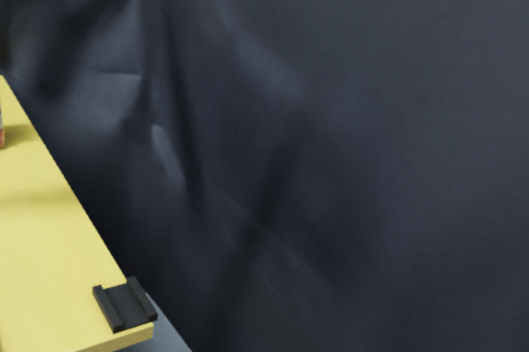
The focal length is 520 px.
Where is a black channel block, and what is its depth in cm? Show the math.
Position in the image: (121, 300)
Edges: (103, 314), (145, 293)
Apparent size = √((145 − 103)² + (314 − 293)²) = 47 px
Physical size ≈ 6.0 cm
Depth = focal length × physical size / apparent size = 520 × 6.0 / 47 = 66.4 cm
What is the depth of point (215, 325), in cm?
141.1
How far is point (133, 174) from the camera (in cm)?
152.6
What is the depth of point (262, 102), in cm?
102.2
